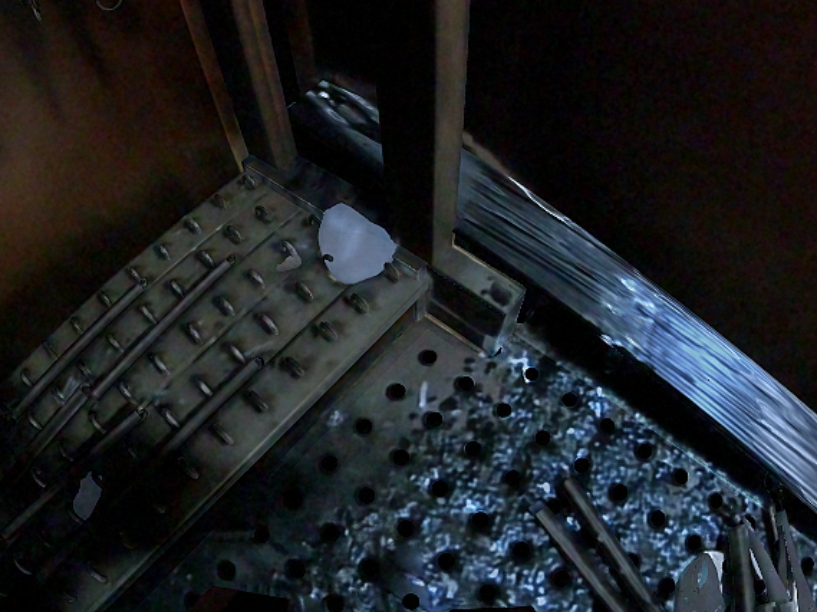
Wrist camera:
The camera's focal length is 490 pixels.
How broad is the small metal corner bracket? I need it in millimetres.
112 millimeters
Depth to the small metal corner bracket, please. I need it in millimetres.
475 millimeters
